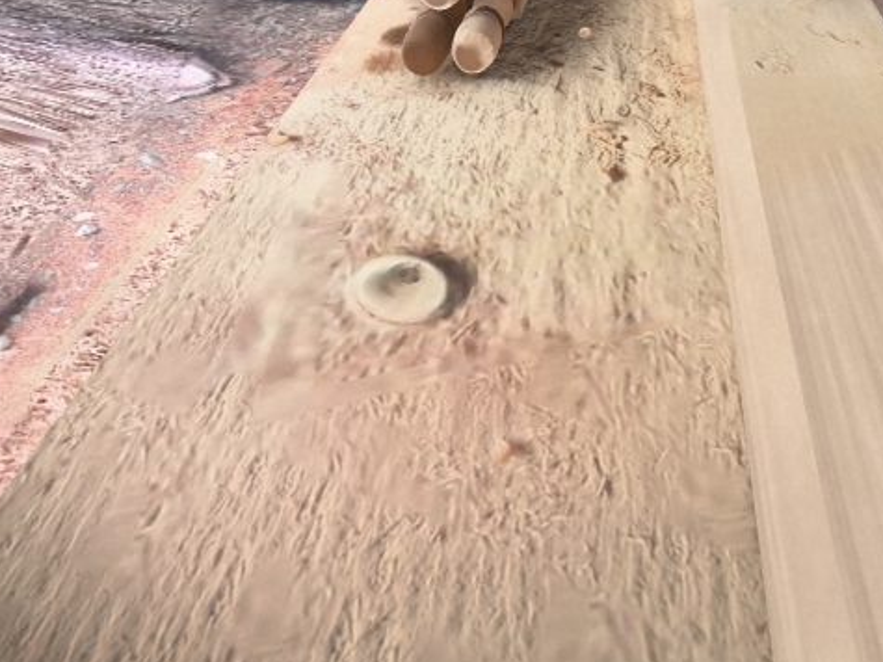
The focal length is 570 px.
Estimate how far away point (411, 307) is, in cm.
51.2
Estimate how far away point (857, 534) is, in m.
0.29
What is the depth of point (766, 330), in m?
0.41
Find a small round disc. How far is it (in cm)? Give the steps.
Pixel: (391, 291)
Endpoints: (355, 284), (466, 284)
Span in the image = 466 - 355 = 111 px
Actual span ≈ 10.4 cm
Distance = focal length · actual span / span in the image = 570 · 10.4 / 111 = 53.4 cm
